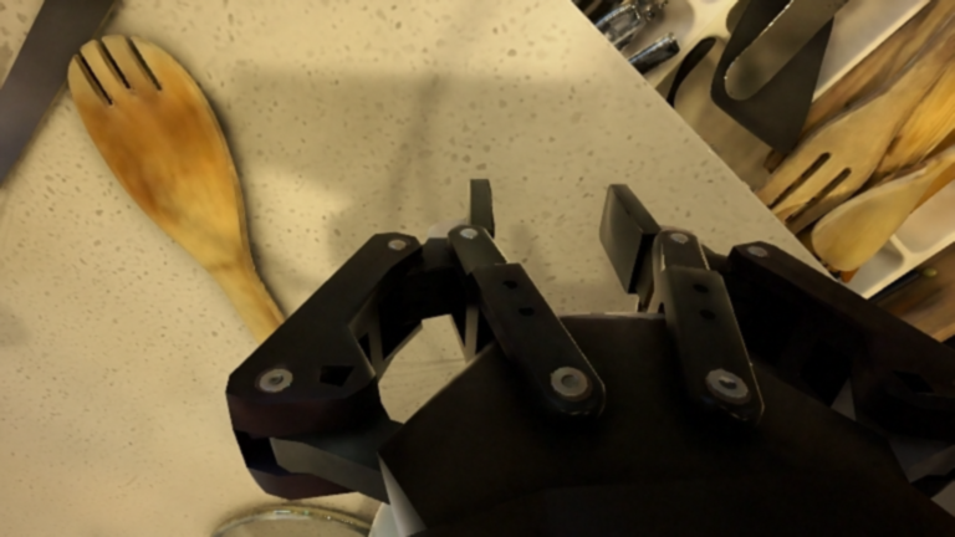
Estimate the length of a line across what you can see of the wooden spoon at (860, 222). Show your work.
Physical size ≈ 9.4 cm
Edge pixels: (823, 261), (922, 161)
Apparent size = sqrt((922 - 823)^2 + (261 - 161)^2) = 141 px
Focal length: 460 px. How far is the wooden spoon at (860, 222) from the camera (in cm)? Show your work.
Depth = focal length * physical size / apparent size = 460 * 9.4 / 141 = 30.7 cm
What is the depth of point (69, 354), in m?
0.29
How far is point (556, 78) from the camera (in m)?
0.21
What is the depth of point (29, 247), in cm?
25.1
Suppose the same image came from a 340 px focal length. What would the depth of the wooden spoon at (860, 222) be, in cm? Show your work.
Depth = focal length * physical size / apparent size = 340 * 9.4 / 141 = 22.7 cm
